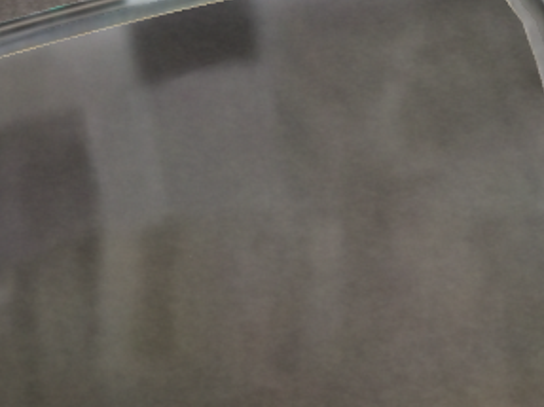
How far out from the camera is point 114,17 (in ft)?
2.498

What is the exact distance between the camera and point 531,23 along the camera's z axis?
0.809 metres

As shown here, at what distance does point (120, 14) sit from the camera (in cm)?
76.2

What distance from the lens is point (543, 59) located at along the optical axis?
81.4 centimetres
